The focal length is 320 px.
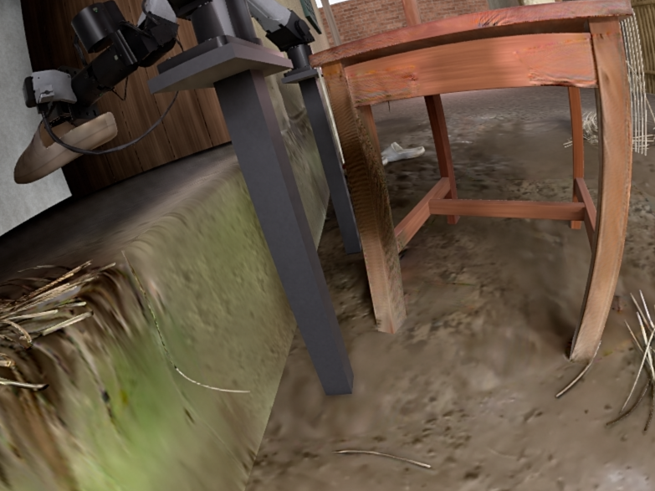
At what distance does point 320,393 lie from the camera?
19.46 inches

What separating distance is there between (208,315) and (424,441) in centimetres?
33.4

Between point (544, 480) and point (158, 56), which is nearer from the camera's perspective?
point (544, 480)

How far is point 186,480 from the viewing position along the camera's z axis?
0.838ft

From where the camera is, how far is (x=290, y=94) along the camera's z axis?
117.1cm

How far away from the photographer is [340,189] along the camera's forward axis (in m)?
0.812

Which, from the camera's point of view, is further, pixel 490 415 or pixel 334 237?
pixel 334 237

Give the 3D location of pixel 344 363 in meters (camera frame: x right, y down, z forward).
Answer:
(0.026, 0.175, 0.458)

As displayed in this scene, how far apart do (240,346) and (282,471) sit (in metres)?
0.191

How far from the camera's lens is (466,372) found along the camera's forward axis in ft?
1.498

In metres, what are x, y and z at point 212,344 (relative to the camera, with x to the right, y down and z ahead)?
(-0.141, 0.125, 0.372)

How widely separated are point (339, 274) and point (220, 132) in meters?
0.633

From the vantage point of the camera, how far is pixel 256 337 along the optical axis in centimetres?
48.9

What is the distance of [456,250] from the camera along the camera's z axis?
76.3 centimetres

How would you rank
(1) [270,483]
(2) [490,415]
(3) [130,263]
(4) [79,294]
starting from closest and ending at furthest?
(4) [79,294]
(3) [130,263]
(1) [270,483]
(2) [490,415]

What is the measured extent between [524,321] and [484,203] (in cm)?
24.7

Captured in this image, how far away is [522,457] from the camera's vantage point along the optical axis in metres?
0.302
